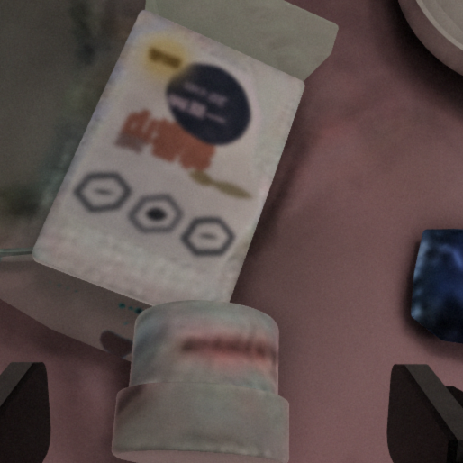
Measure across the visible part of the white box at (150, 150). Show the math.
True size ≈ 7.2 cm
Edge pixels: (91, 115), (260, 216)
Size in the image = √((260 − 91)² + (216 − 115)²) = 197 px
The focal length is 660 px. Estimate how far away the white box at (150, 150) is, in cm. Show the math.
Depth = focal length × true size / size in the image = 660 × 7.2 / 197 = 24.1 cm
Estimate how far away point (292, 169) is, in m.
0.26
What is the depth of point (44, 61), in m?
0.26
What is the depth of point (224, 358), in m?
0.19
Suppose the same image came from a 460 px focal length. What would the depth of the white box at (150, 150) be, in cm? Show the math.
Depth = focal length × true size / size in the image = 460 × 7.2 / 197 = 16.8 cm
